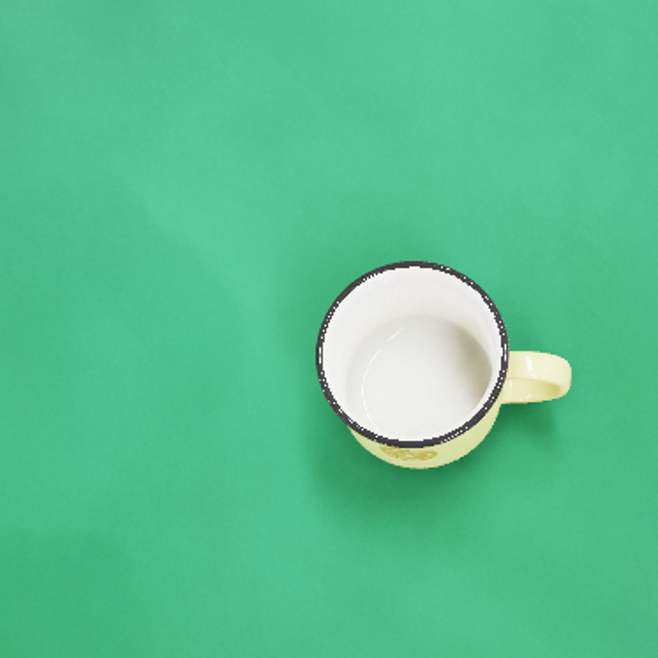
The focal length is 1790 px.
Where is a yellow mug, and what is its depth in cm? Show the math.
Location: (385, 358)
Endpoints: (338, 294), (491, 426)
Apparent size = √((491 - 338)² + (426 - 294)²) = 202 px
Real size ≈ 10.5 cm
Distance = focal length × real size / apparent size = 1790 × 10.5 / 202 = 93.0 cm
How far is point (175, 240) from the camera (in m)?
0.988
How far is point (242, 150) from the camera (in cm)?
100.4
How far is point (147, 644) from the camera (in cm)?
94.0
